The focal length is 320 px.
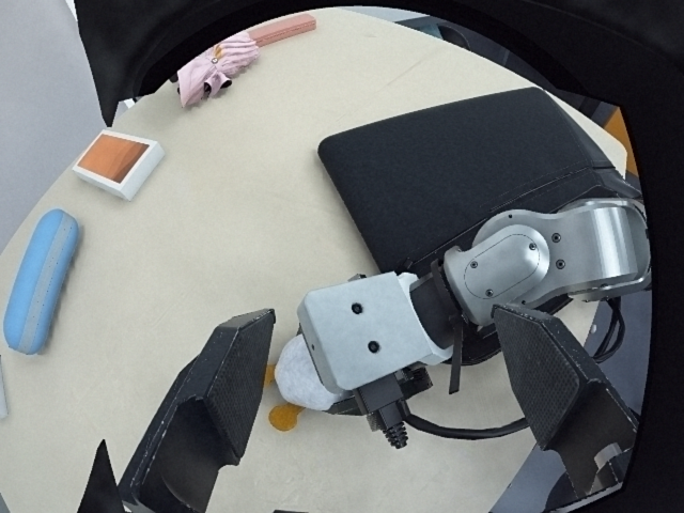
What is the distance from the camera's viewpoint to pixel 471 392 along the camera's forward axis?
0.254 meters

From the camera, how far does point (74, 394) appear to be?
257 mm

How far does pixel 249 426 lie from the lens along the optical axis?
0.076 metres

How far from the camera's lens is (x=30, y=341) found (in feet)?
0.792

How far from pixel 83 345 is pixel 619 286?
19.62 inches

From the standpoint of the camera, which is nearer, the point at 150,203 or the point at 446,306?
the point at 446,306

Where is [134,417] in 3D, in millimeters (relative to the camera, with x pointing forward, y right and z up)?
(251, -218, -169)

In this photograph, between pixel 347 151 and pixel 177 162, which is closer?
pixel 347 151

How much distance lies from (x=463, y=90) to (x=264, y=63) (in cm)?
34.3

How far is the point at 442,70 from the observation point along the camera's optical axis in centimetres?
44.9

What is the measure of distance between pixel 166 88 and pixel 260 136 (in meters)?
0.288

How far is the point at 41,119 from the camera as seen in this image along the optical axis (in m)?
0.485

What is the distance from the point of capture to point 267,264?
316 millimetres

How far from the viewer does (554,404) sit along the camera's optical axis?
61 millimetres

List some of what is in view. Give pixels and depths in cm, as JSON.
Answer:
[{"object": "blue zipped case", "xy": [24, 299], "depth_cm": 24.0}, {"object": "slim pink case", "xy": [290, 34], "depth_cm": 51.2}]

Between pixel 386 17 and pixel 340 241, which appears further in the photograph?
pixel 386 17

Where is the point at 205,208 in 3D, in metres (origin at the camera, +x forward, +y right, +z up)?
(0.350, -0.162, 0.057)

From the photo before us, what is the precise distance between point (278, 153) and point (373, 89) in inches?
7.17
